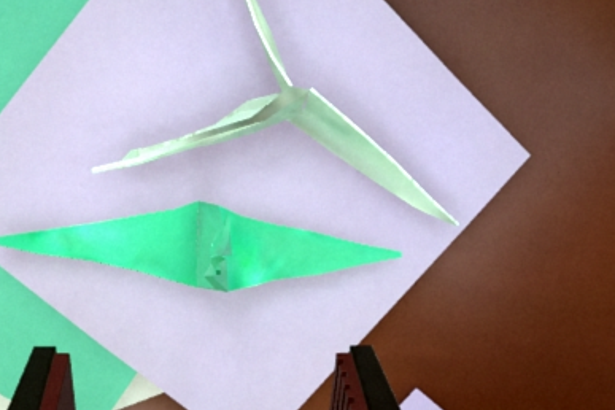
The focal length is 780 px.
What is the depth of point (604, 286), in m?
0.29
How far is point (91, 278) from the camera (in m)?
0.26
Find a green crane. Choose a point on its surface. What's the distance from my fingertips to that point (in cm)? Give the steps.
Where the fingertips would meet: at (202, 386), depth ≈ 16.8 cm
Green crane: at (153, 243), depth ≈ 25.9 cm
Ahead = object depth − fingertip depth = 25.9 − 16.8 = 9.1 cm
Right of the fingertips ≈ -1.6 cm
Down from the fingertips ≈ -3.9 cm
Straight-line distance = √(ahead² + right² + down²) = √(9.1² + (-1.6)² + (-3.9)²) = 10.0 cm
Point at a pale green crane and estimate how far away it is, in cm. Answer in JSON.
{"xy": [267, 110], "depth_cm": 23.3}
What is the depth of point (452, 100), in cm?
26.3
